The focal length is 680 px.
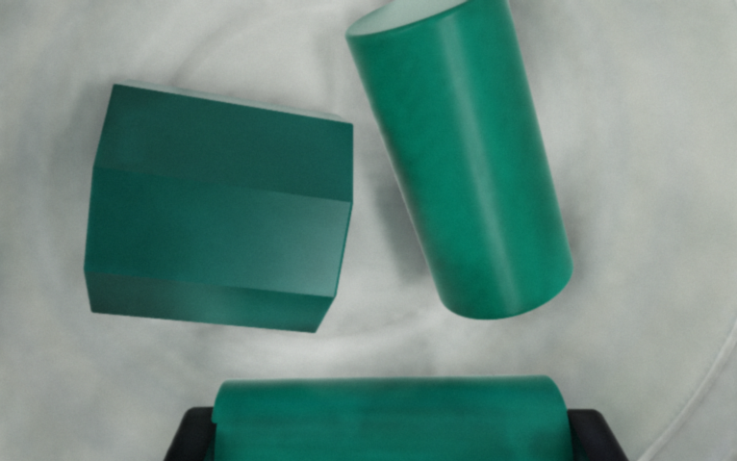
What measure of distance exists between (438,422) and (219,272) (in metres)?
0.044

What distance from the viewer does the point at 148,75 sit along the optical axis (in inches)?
5.18

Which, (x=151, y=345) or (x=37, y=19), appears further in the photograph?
(x=151, y=345)

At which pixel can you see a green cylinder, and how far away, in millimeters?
[447,105], 113 millimeters

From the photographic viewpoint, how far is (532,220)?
12.6cm

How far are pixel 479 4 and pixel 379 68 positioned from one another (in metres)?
0.019

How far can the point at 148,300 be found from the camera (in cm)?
11.3

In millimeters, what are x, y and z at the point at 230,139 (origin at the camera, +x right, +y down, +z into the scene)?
(-22, -15, 109)

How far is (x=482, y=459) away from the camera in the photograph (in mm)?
110

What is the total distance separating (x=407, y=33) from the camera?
4.27 inches

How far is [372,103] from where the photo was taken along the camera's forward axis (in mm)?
122

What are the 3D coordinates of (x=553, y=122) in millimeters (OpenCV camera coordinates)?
(41, -24, 148)

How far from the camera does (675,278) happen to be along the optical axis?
13.0 cm

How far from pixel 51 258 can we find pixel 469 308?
0.270 feet

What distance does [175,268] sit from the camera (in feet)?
0.348

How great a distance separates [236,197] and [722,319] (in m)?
0.087

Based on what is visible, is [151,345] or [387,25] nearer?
[387,25]

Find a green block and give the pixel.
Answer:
(273,241)

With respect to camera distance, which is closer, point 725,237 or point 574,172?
point 725,237
